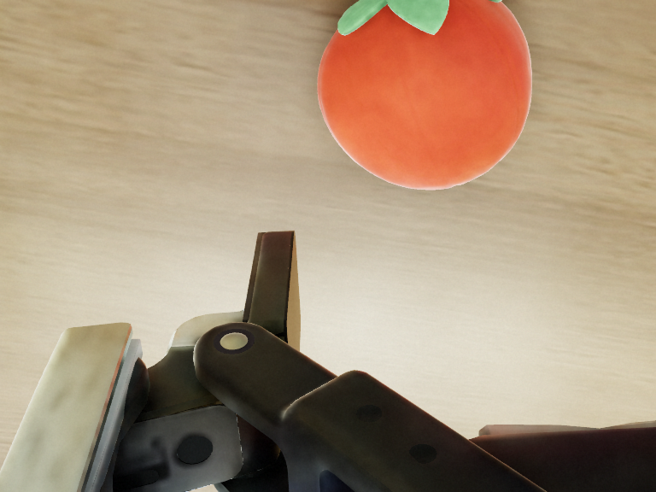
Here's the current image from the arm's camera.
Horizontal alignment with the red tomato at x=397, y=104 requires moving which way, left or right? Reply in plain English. Aligning the TCP with the red tomato at x=397, y=104 requires a shift to the left.
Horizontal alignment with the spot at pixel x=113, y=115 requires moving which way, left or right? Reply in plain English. Aligning the TCP with the spot at pixel x=113, y=115 requires a shift to the left.
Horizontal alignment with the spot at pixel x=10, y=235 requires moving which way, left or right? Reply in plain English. Aligning the TCP with the spot at pixel x=10, y=235 requires a shift to the left.
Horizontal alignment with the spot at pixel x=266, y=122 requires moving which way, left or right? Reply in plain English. Aligning the TCP with the spot at pixel x=266, y=122 requires a shift to the left.
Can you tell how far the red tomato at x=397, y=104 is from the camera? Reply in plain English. Relative to the camera, the red tomato at x=397, y=104 sits at a depth of 18 centimeters.
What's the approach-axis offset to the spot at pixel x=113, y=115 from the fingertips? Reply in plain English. The approach depth from the fingertips to the spot at pixel x=113, y=115 is about 7 centimeters.
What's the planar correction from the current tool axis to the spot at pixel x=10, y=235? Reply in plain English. The sideways and vertical offset from the gripper's axis to the spot at pixel x=10, y=235 is 14 centimeters to the left and 4 centimeters down.
